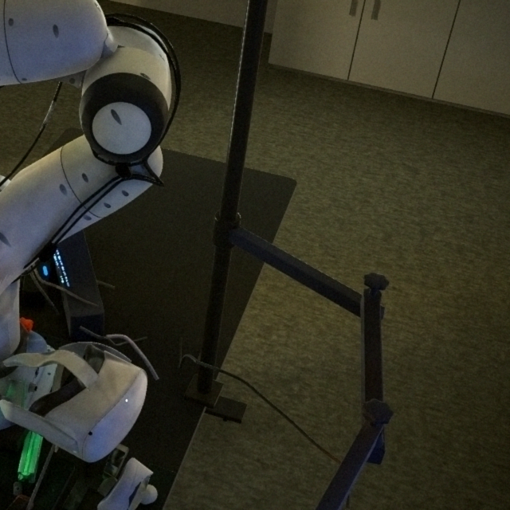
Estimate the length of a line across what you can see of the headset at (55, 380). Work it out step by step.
True size ≈ 20.1 cm
Endpoints: (16, 354), (129, 430)
Size in pixels = √((129 - 16)² + (430 - 354)²) = 136 px
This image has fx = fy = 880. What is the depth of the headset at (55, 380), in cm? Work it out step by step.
Distance = focal length · true size / size in pixels = 880 · 20.1 / 136 = 130.1 cm
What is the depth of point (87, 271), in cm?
172.1
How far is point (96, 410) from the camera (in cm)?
121.2
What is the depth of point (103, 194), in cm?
110.3
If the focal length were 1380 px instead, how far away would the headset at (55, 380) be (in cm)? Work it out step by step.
Distance = focal length · true size / size in pixels = 1380 · 20.1 / 136 = 204.0 cm
